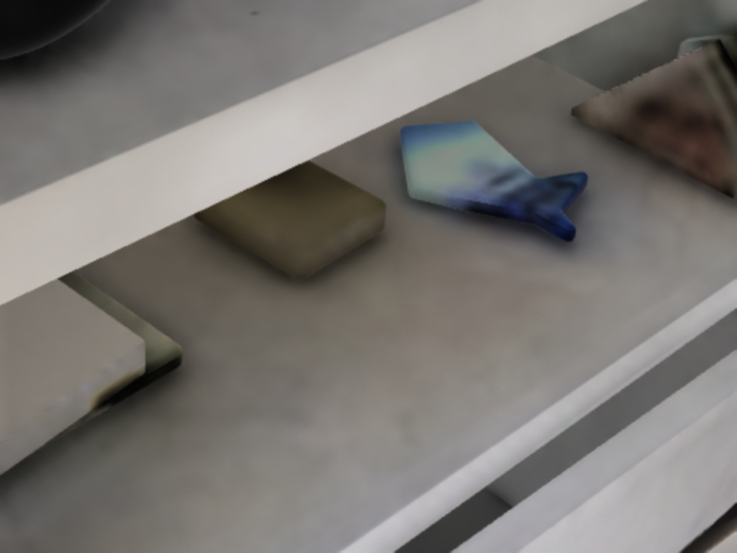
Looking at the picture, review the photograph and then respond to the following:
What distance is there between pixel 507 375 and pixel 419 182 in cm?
12.8

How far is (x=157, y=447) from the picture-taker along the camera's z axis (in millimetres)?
568

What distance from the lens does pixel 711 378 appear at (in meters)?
0.666

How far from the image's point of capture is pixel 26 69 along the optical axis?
389mm

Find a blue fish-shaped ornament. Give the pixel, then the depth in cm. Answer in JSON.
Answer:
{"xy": [507, 190], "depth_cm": 70.4}

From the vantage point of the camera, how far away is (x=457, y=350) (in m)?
0.624

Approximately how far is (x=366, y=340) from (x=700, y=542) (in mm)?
267

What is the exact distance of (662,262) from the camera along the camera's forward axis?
68.2 centimetres

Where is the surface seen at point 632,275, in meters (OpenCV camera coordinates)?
(0.116, 0.000, 0.673)

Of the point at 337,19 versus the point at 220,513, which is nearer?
the point at 337,19

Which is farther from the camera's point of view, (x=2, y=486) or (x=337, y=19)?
(x=2, y=486)

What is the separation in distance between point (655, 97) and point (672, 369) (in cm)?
15.4

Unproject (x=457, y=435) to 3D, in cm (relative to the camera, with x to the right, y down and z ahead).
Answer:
(3.4, 6.1, 58.3)

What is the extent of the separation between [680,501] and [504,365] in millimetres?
119

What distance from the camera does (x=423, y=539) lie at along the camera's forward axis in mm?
919

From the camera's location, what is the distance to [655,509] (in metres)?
0.658

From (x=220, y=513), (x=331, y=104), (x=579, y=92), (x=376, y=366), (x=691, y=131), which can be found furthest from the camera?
(x=579, y=92)

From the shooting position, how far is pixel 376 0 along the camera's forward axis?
432 millimetres
